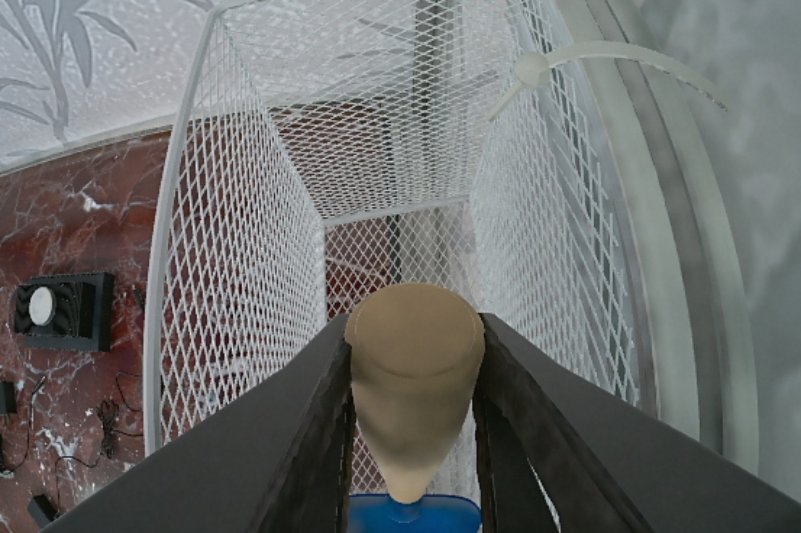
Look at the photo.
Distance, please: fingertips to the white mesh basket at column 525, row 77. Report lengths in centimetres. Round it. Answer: 6 cm
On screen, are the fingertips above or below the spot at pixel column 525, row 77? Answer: below
